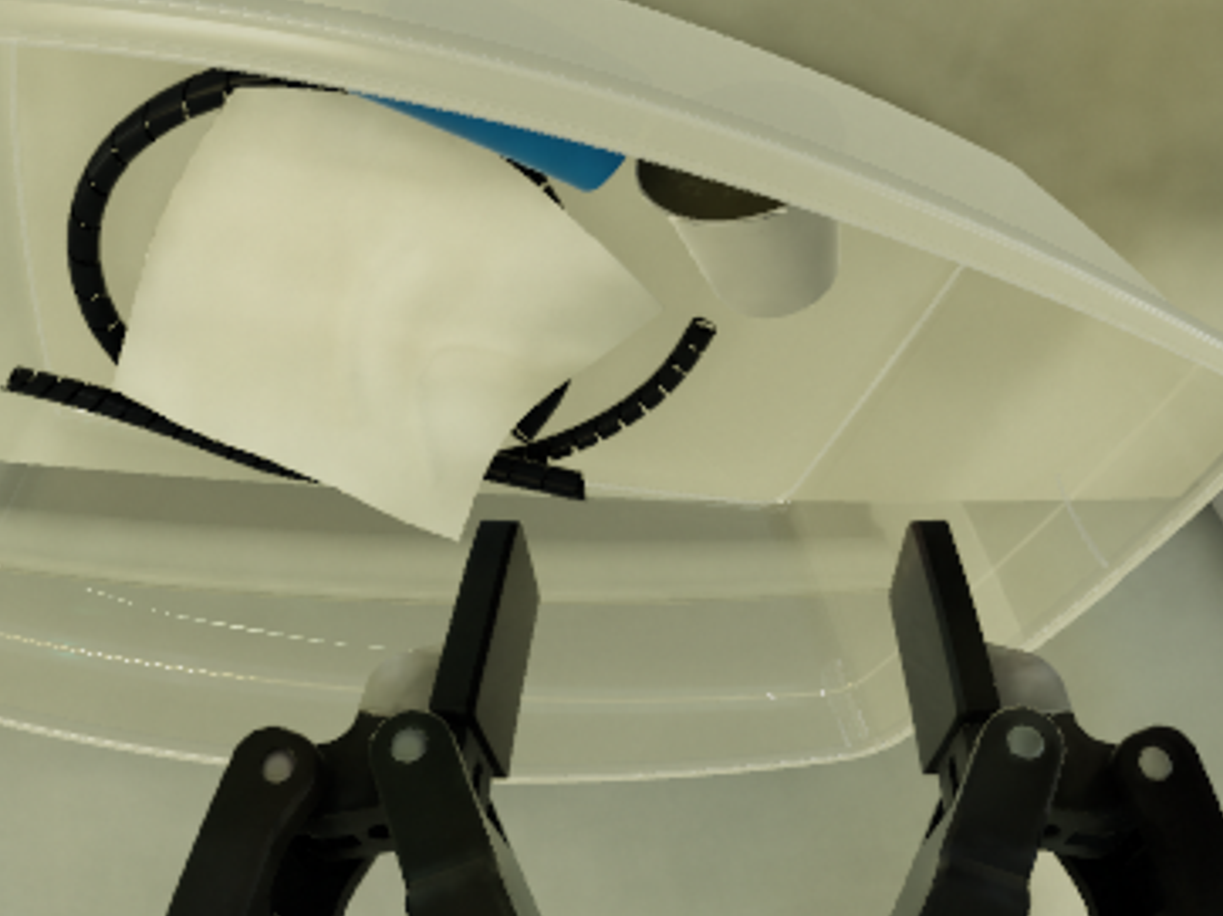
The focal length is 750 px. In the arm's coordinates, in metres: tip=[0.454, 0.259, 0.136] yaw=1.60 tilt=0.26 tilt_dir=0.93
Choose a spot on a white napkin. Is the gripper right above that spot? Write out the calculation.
White napkin: pixel (407, 322)
Where the gripper would land: (632, 216)
Gap right in the image: about -0.067 m
Gap up in the image: about -0.017 m
Image right, in the arm's axes = (cos(yaw), sin(yaw)) = (cos(1.60), sin(1.60)) = (-0.029, 1.000)
Image up, in the arm's axes = (-sin(yaw), cos(yaw)) = (-1.000, -0.029)
Move = gap right * image right + gap up * image up = -0.067 * (-0.029, 1.000) + (-0.017) * (-1.000, -0.029) = (0.019, -0.067) m
Target = tip + move = (0.454, 0.259) + (0.019, -0.067) = (0.473, 0.192) m
Distance to move = sqrt(0.019^2 + (-0.067)^2) = 0.070 m
Lined up (within 0.02 m)? 0.070 >= 0.02, so no
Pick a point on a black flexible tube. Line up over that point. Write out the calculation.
Black flexible tube: pixel (109, 400)
Where the gripper would land: (632, 216)
Gap right in the image: about -0.164 m
Gap up in the image: about -0.014 m
Image right, in the arm's axes = (cos(yaw), sin(yaw)) = (cos(1.60), sin(1.60)) = (-0.029, 1.000)
Image up, in the arm's axes = (-sin(yaw), cos(yaw)) = (-1.000, -0.029)
Move = gap right * image right + gap up * image up = -0.164 * (-0.029, 1.000) + (-0.014) * (-1.000, -0.029) = (0.019, -0.164) m
Target = tip + move = (0.454, 0.259) + (0.019, -0.164) = (0.473, 0.095) m
Distance to move = sqrt(0.019^2 + (-0.164)^2) = 0.165 m
Lined up before the move (within 0.02 m)? 0.165 >= 0.02, so no
